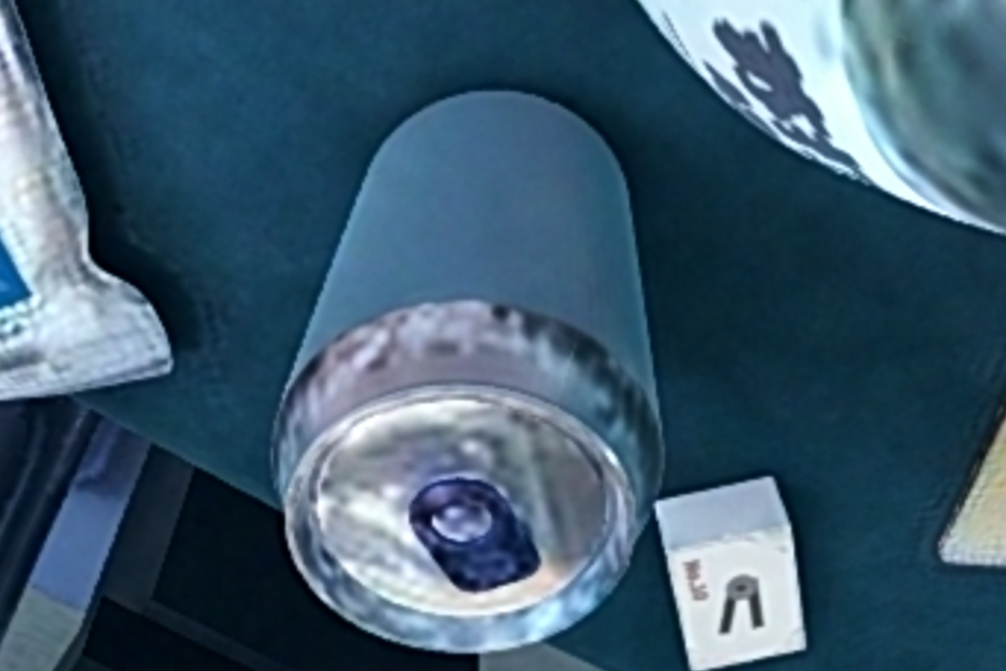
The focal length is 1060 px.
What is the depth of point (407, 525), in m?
0.168
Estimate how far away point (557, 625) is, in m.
0.176
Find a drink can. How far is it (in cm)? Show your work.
Position in the image: (498, 466)
Edge pixels: (314, 313), (661, 439)
Apparent size = sqrt((661 - 314)**2 + (439 - 313)**2) = 369 px
Physical size ~ 6.1 cm
Depth = focal length * physical size / apparent size = 1060 * 6.1 / 369 = 17.5 cm
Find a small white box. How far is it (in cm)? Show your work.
Position in the image: (722, 593)
Edge pixels: (674, 587), (793, 561)
Apparent size = sqrt((793 - 674)**2 + (587 - 561)**2) = 122 px
Physical size ~ 3.7 cm
Depth = focal length * physical size / apparent size = 1060 * 3.7 / 122 = 32.1 cm
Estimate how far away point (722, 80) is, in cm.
12.5
